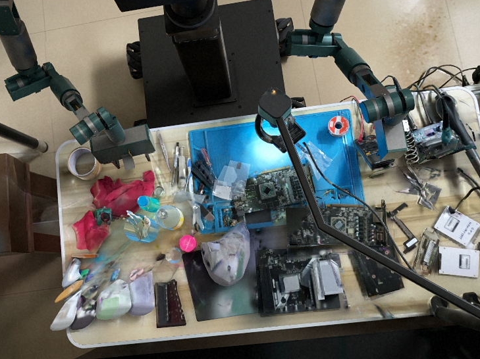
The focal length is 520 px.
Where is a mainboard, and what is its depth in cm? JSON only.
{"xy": [294, 272], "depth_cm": 138.6}
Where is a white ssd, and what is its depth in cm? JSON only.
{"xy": [461, 262], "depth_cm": 133.9}
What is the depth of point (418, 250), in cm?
135.6
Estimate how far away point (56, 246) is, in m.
2.14
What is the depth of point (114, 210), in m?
1.47
